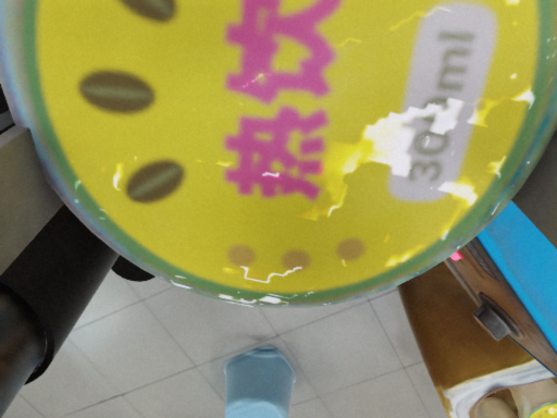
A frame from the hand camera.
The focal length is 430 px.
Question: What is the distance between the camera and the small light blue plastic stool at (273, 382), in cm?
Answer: about 159.9cm

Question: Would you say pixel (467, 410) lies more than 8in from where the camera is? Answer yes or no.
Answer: yes

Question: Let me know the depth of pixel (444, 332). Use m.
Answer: about 0.505m

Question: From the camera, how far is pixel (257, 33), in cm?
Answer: about 6.3cm

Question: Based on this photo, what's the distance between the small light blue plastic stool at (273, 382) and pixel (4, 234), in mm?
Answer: about 1660mm

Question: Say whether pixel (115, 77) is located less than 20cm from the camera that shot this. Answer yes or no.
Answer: yes

